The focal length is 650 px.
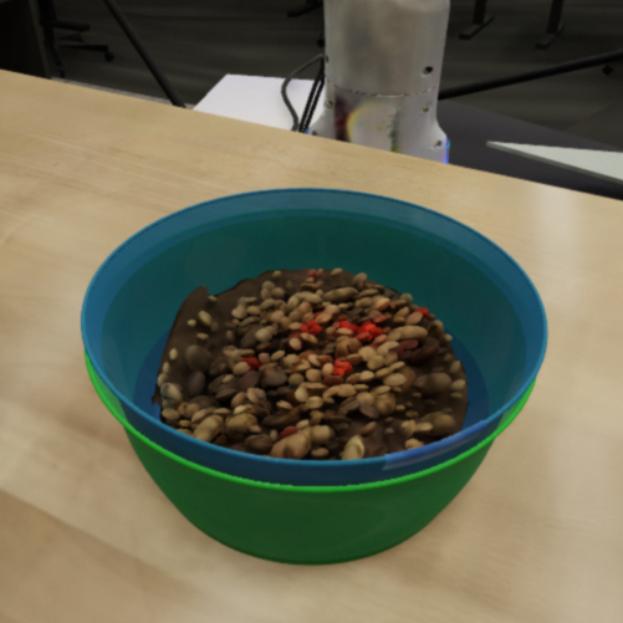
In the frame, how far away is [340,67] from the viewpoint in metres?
0.583

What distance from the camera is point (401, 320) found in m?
0.202

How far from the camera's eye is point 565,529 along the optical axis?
0.587 ft

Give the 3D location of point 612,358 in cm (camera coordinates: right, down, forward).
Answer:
(11.1, 1.7, 23.8)

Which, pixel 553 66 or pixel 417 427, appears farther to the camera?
pixel 553 66

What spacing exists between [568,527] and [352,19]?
1.590 ft

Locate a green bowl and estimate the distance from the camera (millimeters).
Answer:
(377, 506), 140 millimeters

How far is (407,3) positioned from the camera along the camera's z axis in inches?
21.05

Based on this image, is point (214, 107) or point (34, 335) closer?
point (34, 335)

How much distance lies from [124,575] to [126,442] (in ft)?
0.149

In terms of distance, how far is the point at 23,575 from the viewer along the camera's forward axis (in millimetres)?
164

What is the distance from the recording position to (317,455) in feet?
0.535

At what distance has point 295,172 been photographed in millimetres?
360

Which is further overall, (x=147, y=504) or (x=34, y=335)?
(x=34, y=335)

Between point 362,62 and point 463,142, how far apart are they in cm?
41.0

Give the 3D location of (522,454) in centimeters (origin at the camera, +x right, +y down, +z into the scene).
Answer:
(6.5, 4.4, 20.0)

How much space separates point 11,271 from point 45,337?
0.052m

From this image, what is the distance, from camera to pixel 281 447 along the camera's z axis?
164 mm
